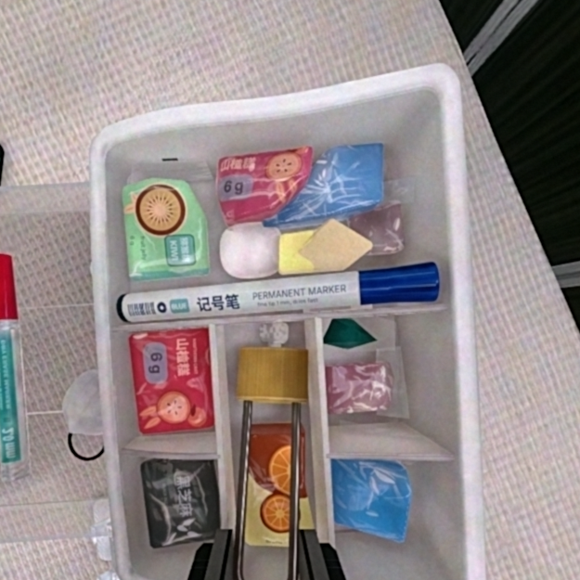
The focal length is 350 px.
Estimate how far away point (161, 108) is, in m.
0.366
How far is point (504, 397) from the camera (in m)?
0.371
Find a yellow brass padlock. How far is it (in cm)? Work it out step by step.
Location: (269, 378)
Edge pixels: (239, 466), (299, 467)
Apparent size = sqrt((299 - 239)**2 + (467 - 466)**2) = 60 px
True size ~ 2.7 cm
Distance from the camera = focal length * true size / apparent size = 350 * 2.7 / 60 = 15.8 cm
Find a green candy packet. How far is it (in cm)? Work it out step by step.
Location: (157, 190)
Edge pixels: (165, 158), (175, 278)
Apparent size = sqrt((175 - 165)**2 + (278 - 158)**2) = 120 px
True size ~ 5.9 cm
Distance from the camera = focal length * true size / apparent size = 350 * 5.9 / 120 = 17.2 cm
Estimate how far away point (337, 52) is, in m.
0.367
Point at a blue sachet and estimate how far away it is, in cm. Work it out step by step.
Location: (331, 186)
Edge pixels: (327, 149), (342, 220)
Apparent size = sqrt((342 - 327)**2 + (220 - 149)**2) = 73 px
True size ~ 3.4 cm
Distance from the camera = focal length * true size / apparent size = 350 * 3.4 / 73 = 16.3 cm
